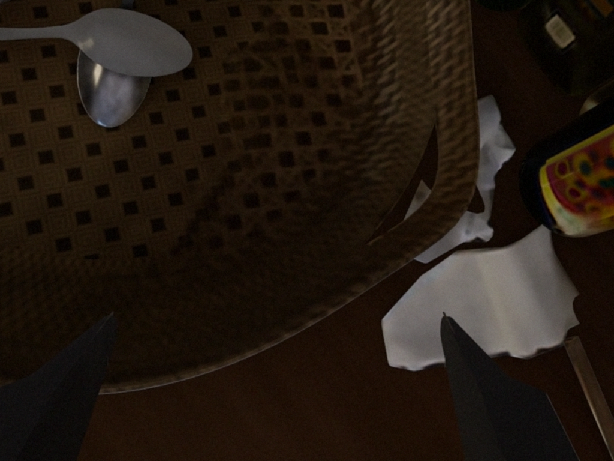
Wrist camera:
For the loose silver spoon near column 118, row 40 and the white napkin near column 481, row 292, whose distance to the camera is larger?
The white napkin.
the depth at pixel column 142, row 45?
Approximately 12.9 inches.
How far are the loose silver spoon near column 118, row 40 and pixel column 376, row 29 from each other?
Approximately 6.9 inches.
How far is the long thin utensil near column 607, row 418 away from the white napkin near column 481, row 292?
Approximately 4.6 inches.
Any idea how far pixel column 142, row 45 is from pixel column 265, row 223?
Approximately 5.1 inches.
